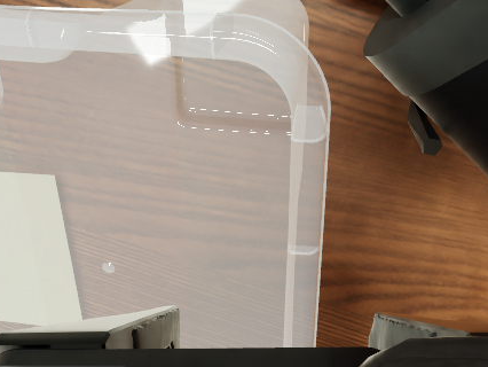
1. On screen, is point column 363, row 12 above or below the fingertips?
Above
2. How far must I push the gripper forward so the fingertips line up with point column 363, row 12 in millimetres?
137 mm
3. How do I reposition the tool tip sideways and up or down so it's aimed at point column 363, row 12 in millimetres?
44 mm right / 95 mm up
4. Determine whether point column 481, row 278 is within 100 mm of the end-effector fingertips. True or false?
False
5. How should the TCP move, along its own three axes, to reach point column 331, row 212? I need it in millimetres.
36 mm right / 14 mm down / 170 mm forward
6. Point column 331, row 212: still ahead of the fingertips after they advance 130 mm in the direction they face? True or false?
True
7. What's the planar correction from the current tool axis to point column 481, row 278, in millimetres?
121 mm right / 51 mm down
